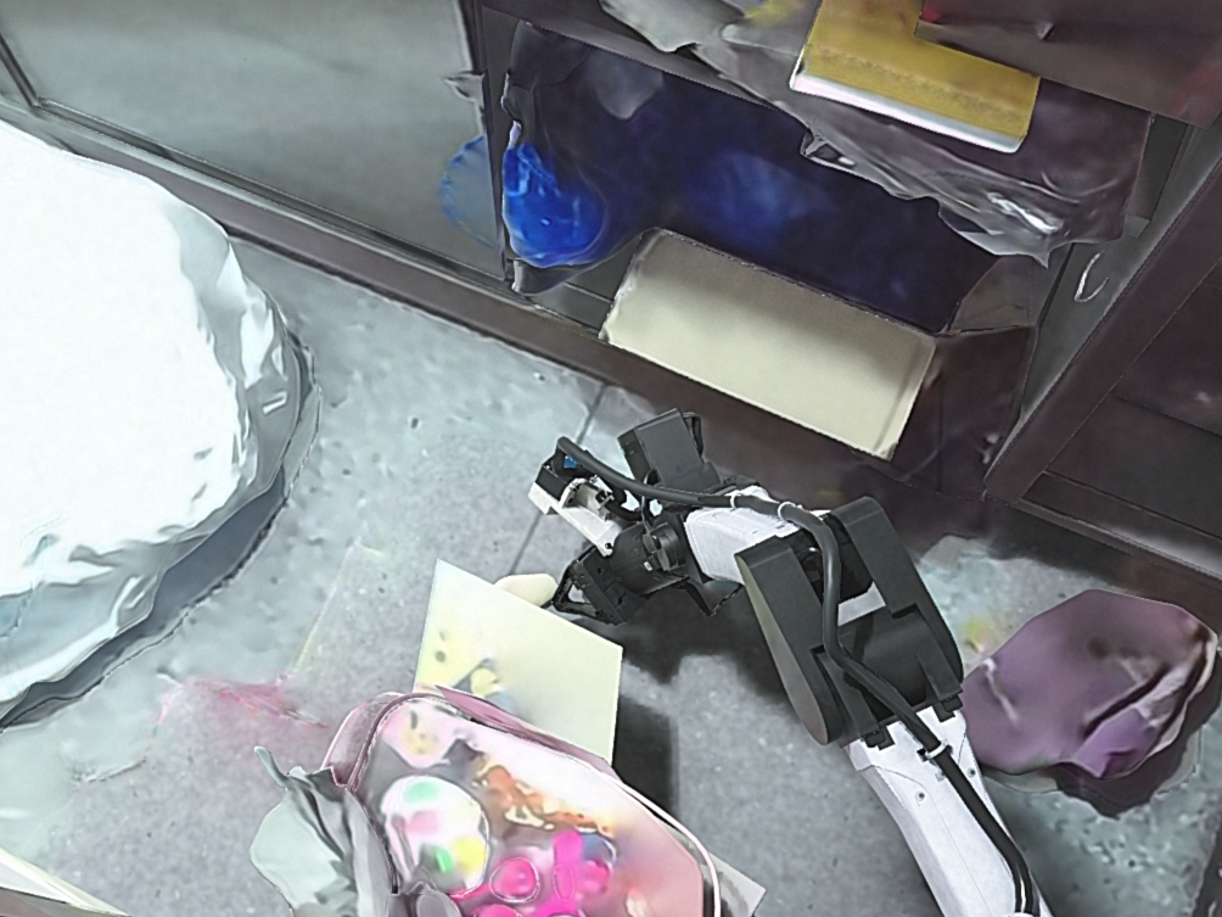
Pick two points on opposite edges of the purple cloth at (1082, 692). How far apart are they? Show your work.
Real size ~ 15.9 cm
Edge pixels: (1068, 762), (1105, 589)
Size in the image = sqrt((1105 - 1068)**2 + (762 - 589)**2) = 177 px
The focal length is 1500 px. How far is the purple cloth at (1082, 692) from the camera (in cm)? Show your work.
Depth = focal length * real size / size in the image = 1500 * 15.9 / 177 = 134.7 cm
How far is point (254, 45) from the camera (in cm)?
118.6
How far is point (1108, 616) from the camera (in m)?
1.28
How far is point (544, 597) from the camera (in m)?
1.38
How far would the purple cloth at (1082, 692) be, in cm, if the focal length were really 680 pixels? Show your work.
Depth = focal length * real size / size in the image = 680 * 15.9 / 177 = 61.1 cm
